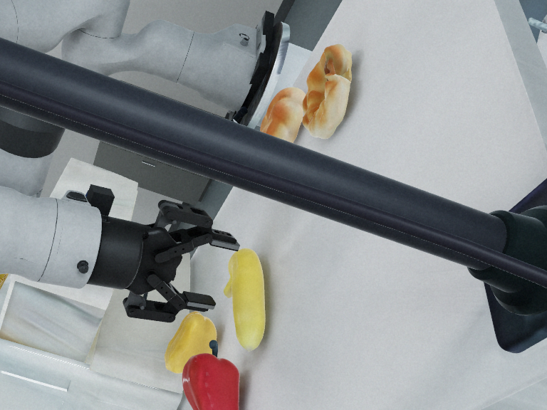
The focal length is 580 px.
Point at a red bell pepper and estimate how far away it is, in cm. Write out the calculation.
Location: (209, 371)
Edges: (182, 374), (239, 374)
Apparent span = 239 - 182 = 57 px
Physical span ≈ 6.5 cm
Distance = focal length * physical span / apparent span = 580 * 6.5 / 57 = 66.1 cm
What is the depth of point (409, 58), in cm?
50.8
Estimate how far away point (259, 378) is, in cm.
60.9
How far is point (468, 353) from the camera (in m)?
0.314
